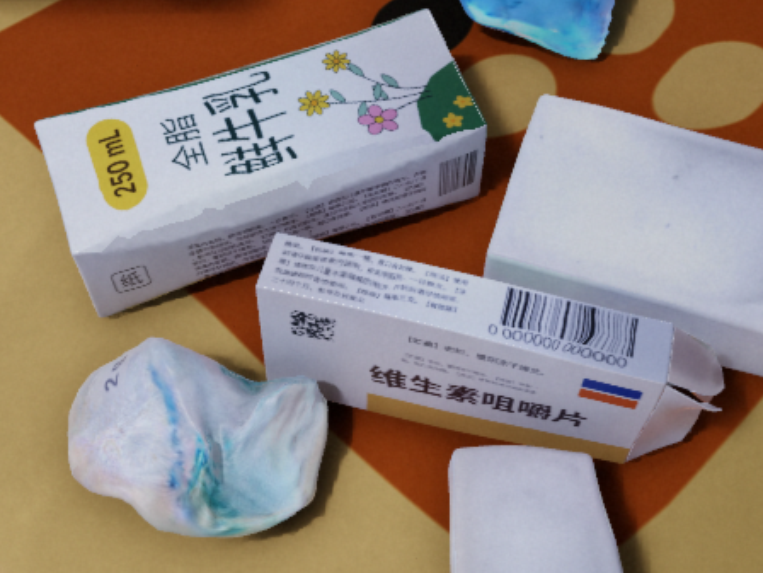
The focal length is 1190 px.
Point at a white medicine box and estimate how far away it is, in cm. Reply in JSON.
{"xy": [385, 309], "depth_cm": 30.3}
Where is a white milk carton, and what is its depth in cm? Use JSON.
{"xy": [172, 152], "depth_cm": 33.8}
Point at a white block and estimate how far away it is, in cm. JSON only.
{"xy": [515, 517], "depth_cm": 29.6}
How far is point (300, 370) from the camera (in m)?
0.33
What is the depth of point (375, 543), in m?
0.33
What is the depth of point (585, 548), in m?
0.29
